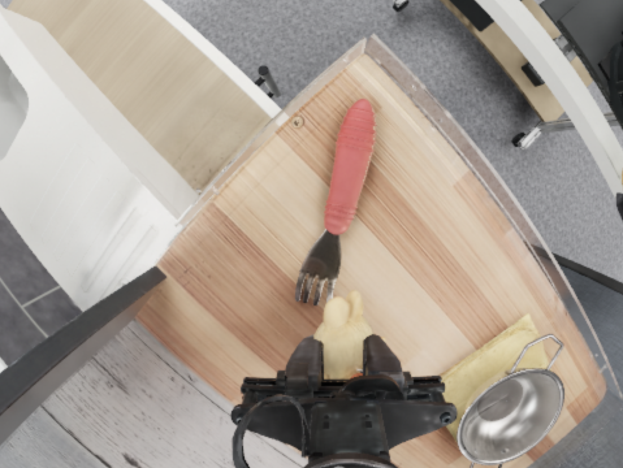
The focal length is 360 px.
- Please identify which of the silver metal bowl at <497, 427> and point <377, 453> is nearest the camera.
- Looking at the silver metal bowl at <497, 427> and point <377, 453>, the camera sits closer to point <377, 453>.
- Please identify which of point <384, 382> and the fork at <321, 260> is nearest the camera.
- Looking at point <384, 382> and the fork at <321, 260>, the camera sits closer to point <384, 382>.
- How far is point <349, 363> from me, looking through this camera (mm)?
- Point <349, 363> appears at a camera distance of 188 millimeters.
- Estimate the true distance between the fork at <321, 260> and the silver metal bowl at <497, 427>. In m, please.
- Going straight from the fork at <321, 260> to the silver metal bowl at <497, 427> covers 0.216 meters.
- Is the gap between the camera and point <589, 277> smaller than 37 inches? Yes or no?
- yes
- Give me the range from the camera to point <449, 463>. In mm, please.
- Seen from the camera, point <449, 463> lies at a depth of 266 millimeters.
